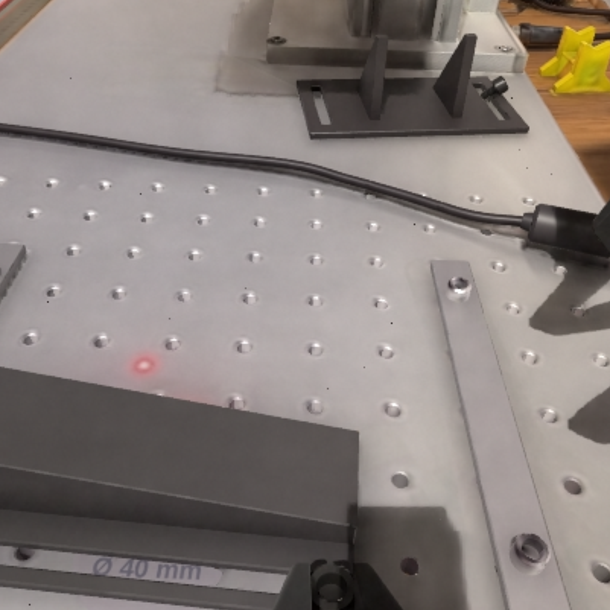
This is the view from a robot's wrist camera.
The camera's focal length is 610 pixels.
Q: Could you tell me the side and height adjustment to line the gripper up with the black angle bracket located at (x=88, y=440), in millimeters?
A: left 60 mm; up 6 mm
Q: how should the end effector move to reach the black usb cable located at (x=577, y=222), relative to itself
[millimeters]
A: right 106 mm; up 40 mm; forward 151 mm
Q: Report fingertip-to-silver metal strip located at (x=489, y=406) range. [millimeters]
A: roughly 95 mm
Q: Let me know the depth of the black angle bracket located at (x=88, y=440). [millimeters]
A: roughly 158 mm
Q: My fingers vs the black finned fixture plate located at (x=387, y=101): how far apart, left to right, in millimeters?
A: right 46 mm
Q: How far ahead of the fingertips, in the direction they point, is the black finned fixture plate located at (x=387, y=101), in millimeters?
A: roughly 282 mm
